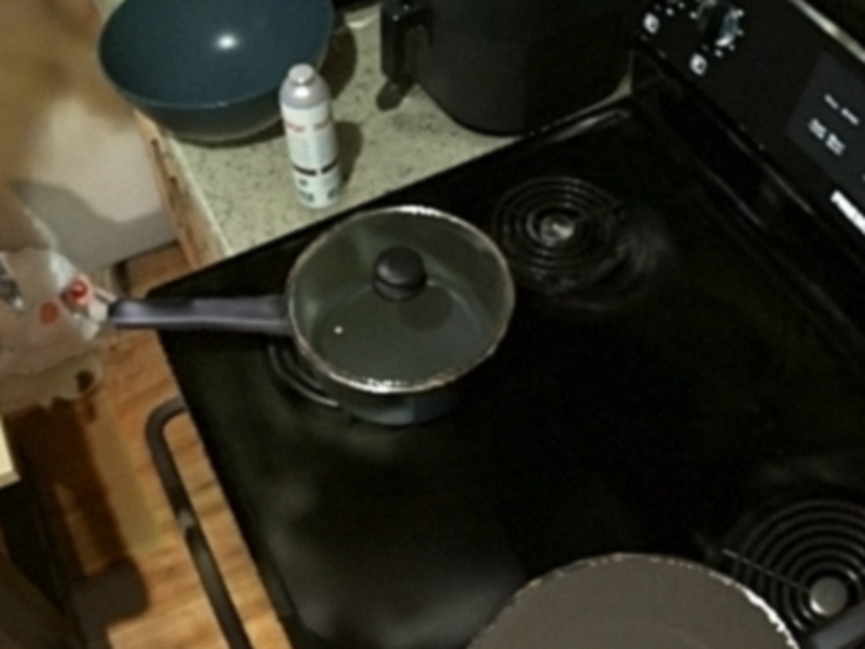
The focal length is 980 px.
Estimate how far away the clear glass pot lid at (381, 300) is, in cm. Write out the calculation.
Physical size: about 19.6 cm
Edges: (285, 300), (514, 300)
Apparent size = 514 - 285 = 229 px
Depth = focal length * physical size / apparent size = 980 * 19.6 / 229 = 83.9 cm
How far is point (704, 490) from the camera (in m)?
0.797
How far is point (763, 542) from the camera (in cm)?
74.2
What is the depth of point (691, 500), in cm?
79.2
